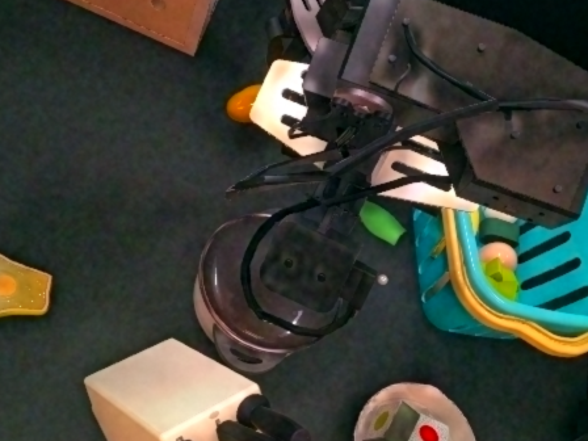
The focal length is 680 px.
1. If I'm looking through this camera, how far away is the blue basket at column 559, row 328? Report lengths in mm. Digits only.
551
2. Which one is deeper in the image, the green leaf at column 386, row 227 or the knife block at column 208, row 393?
green leaf
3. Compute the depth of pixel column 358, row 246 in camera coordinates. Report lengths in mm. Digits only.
378
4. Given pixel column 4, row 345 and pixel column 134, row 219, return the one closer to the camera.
pixel column 4, row 345
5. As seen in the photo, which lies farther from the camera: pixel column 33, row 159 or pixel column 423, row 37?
pixel column 33, row 159
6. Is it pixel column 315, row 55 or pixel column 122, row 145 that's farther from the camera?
pixel column 122, row 145
